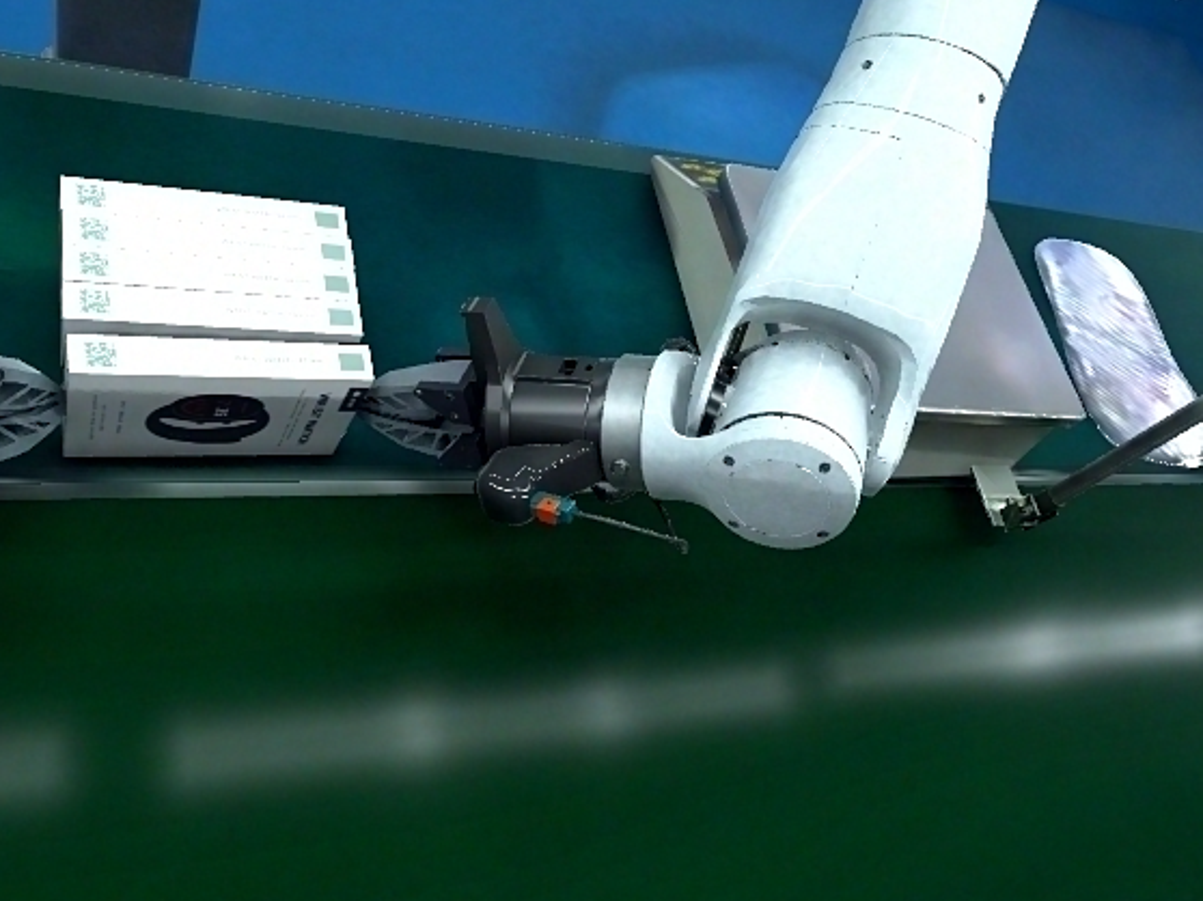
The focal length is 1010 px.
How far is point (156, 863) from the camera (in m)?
0.53
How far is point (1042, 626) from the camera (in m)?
0.86
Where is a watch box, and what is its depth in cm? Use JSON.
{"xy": [249, 205], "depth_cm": 60.7}
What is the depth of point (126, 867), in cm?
52.8
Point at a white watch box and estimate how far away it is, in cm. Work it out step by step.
Location: (220, 417)
Edges: (64, 395), (365, 395)
Apparent size = 365 - 64 = 301 px
Physical size ~ 16.3 cm
Depth = focal length * physical size / apparent size = 1010 * 16.3 / 301 = 54.7 cm
